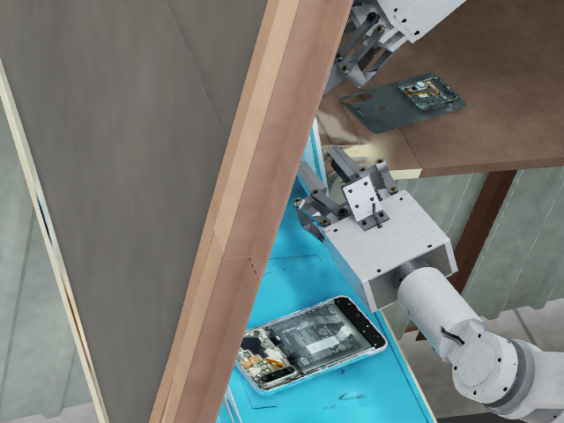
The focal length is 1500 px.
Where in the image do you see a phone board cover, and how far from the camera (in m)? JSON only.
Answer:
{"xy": [431, 95], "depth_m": 1.804}

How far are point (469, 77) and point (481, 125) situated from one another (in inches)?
3.67

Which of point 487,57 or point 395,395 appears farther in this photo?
point 487,57

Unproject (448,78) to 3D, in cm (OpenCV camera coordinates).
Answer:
(20.6, -16.4, 185.0)

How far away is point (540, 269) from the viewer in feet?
9.34

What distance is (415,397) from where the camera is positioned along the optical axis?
143.2 cm

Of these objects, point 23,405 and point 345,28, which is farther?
point 23,405

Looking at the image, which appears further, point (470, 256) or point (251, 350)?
point (470, 256)

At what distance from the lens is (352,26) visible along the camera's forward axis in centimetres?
148.4

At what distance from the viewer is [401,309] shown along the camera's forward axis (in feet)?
8.88

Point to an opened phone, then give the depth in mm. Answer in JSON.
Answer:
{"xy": [323, 334], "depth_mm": 1457}

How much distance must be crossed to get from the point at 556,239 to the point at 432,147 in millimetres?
1118

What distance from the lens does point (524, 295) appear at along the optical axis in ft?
9.48

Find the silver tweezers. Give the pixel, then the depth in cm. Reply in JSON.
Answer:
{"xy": [233, 403], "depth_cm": 136.4}

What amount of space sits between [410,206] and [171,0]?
15.12 inches

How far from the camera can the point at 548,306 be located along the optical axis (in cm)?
293.5

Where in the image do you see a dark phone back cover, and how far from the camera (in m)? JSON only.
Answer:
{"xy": [393, 114], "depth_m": 1.765}

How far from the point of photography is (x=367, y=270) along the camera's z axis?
1.35 m

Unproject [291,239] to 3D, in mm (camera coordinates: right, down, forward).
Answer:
(10, 29, 1558)

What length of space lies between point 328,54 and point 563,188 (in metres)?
1.86

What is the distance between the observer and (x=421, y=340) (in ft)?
9.12
